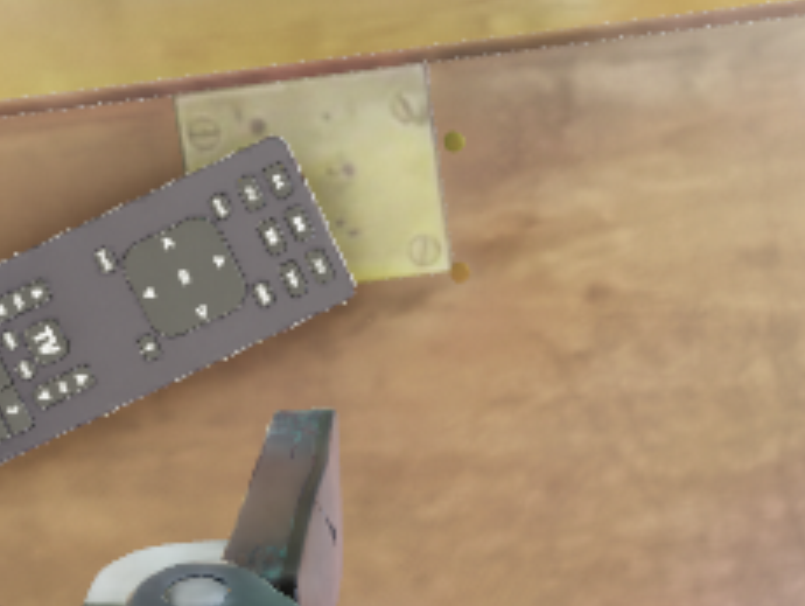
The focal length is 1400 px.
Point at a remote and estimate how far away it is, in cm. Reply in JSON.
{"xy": [8, 334], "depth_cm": 42.1}
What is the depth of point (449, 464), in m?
0.463
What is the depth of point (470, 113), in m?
0.449
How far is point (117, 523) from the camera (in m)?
0.458
